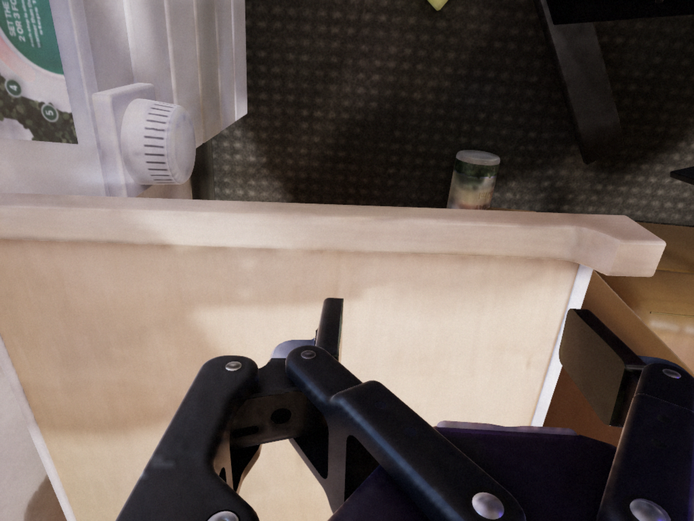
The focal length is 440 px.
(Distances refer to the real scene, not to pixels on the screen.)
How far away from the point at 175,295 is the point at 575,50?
79.0 centimetres

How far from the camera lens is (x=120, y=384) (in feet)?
0.928

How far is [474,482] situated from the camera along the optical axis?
2.81 inches

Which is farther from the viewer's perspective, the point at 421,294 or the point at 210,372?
the point at 421,294

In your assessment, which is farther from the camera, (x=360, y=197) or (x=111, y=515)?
(x=360, y=197)

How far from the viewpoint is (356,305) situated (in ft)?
0.821

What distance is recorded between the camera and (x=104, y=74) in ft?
0.999

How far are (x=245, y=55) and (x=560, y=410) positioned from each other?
656mm

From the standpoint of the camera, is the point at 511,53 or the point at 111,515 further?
the point at 511,53

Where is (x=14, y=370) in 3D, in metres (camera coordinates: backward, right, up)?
(-0.279, -0.213, -0.070)

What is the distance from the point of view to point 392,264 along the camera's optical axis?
238 mm

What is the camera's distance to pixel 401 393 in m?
0.280

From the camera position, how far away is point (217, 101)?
554 mm

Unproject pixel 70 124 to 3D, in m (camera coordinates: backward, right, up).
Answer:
(-0.295, -0.187, 0.092)

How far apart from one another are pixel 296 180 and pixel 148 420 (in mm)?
703

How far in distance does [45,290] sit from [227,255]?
0.365ft

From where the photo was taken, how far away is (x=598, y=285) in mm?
599

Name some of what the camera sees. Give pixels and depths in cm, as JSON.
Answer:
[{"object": "spray bottle", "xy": [477, 171], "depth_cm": 83.6}]
